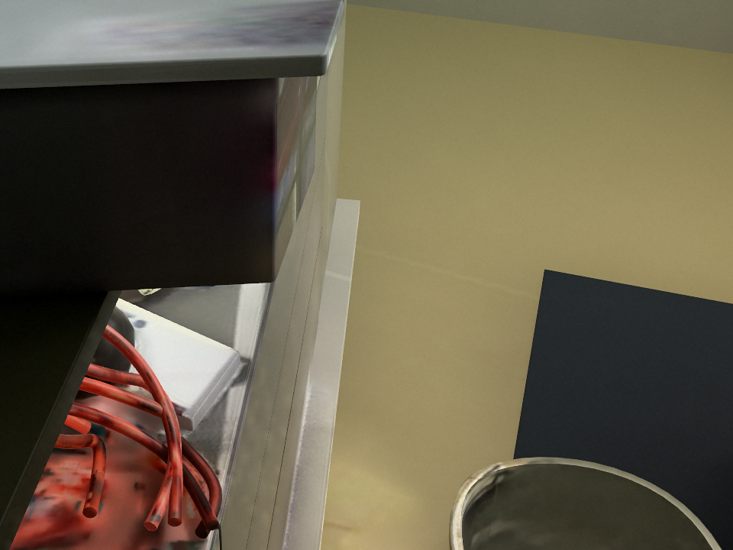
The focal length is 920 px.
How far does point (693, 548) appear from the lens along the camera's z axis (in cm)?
121.0

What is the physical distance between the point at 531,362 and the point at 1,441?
1.435 metres

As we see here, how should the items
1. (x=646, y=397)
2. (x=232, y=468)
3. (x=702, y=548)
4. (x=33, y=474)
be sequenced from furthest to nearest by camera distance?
(x=646, y=397) > (x=702, y=548) > (x=232, y=468) > (x=33, y=474)

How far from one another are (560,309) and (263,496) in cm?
108.6

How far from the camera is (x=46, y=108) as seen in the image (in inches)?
15.01

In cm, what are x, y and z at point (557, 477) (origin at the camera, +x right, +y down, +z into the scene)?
(26.4, 28.0, 128.6)

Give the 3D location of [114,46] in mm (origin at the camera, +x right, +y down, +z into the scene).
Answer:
(-104, -95, 377)

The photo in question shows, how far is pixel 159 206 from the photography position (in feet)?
1.377

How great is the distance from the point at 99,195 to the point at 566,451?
4.178 feet

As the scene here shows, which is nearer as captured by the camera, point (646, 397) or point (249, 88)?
point (249, 88)

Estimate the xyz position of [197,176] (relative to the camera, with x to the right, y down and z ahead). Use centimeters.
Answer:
(-7.7, -4.5, 41.3)

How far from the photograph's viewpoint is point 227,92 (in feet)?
1.283

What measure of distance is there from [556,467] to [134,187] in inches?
38.82

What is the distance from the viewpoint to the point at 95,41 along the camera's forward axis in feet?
1.249

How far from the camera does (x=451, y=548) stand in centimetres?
115.4

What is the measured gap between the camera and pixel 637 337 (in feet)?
5.898

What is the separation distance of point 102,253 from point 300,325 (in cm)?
76.2

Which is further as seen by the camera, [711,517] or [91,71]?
[711,517]

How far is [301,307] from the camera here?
1.176m

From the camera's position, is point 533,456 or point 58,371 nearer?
point 58,371

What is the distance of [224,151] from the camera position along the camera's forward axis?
0.408 metres

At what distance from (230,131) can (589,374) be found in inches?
55.40

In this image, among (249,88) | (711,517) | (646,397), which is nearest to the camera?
(249,88)
